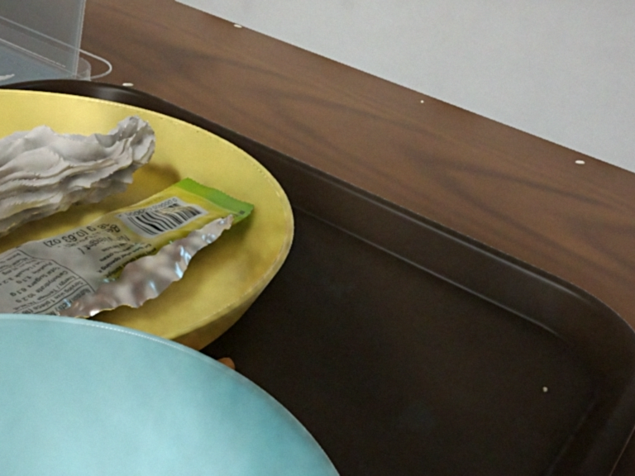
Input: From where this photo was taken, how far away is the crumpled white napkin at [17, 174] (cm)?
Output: 26.1
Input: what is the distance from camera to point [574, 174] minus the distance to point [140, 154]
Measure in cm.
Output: 13.6
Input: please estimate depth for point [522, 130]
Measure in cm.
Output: 47.9
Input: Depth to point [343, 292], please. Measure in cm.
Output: 27.2
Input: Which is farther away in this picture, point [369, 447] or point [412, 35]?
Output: point [412, 35]
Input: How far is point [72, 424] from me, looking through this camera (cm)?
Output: 16.1
